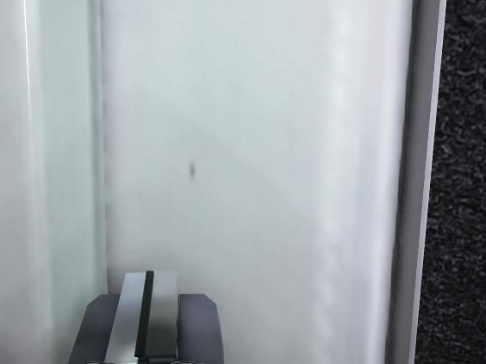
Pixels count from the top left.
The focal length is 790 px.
> How far away along the pointing direction is the point at column 252, row 45 from the gripper fingertips? Answer in cm. Tell me briefly.
2.4cm in the pointing direction.
> Tell me how far the end effector's fingertips are from the point at column 208, row 238. Answer in cm. Tell me briefly.
3.1cm, roughly.
> left or right to line up w/ the point at column 9, row 95? Tell me briefly.
Left, no doubt.
> lateral/vertical alignment correction for the point at column 252, row 45
Answer in cm. Answer in a sentence.
Move the gripper 2.0cm right and 5.0cm up.
> What advance is still needed to bring the fingertips level with the point at column 9, row 95? Answer in cm. Tell me briefly.
1.5cm along the approach axis.
> Please tell me how far I should go up or down in the gripper frame to center on the point at column 9, row 95. Answer in cm. Tell me briefly.
About 4.1cm up.
